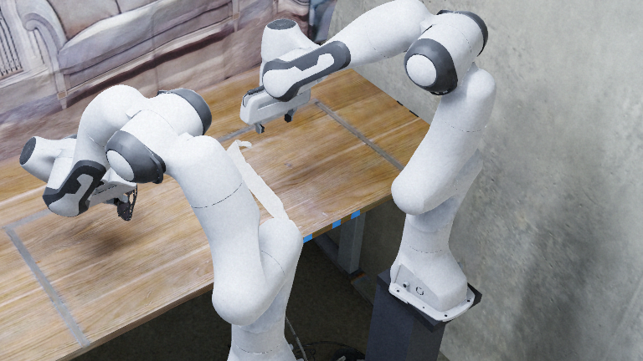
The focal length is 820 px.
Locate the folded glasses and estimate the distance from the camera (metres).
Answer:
[126,211], 2.048 metres

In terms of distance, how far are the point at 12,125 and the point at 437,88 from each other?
126.7cm

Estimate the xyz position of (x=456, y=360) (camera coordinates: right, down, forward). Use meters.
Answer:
(0.486, 0.649, 2.951)

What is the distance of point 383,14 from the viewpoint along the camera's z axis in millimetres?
1675

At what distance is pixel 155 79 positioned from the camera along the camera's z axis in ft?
8.322

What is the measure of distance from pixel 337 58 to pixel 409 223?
1.451 ft

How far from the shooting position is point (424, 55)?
157.9cm

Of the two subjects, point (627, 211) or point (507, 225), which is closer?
point (627, 211)

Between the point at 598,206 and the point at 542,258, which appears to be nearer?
the point at 598,206

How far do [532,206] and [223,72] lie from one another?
3.544ft

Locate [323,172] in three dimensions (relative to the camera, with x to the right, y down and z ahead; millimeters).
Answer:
(6, -23, 2402)

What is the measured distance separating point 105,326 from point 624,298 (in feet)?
4.430

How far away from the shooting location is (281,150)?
2.467m

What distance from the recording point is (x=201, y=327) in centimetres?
303.5

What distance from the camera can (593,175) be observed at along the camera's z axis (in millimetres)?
2146

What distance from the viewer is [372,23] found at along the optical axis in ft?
5.551

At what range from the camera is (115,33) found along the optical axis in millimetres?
2299

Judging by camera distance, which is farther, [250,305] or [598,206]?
[598,206]
